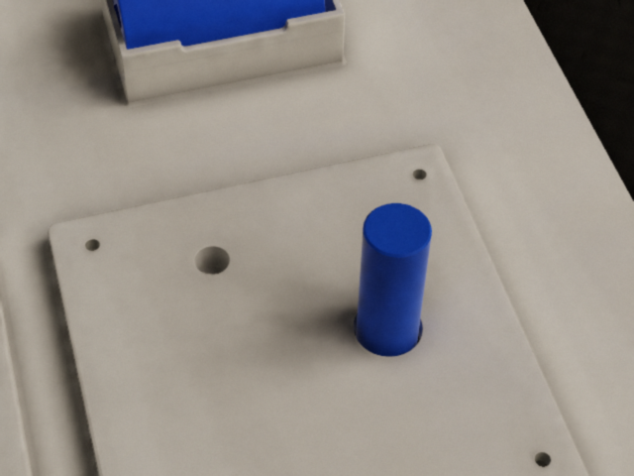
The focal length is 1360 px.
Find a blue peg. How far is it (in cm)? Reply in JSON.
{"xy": [401, 228], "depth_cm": 31.0}
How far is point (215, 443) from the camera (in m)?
0.32
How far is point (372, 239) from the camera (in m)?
0.31
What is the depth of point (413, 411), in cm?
32.7
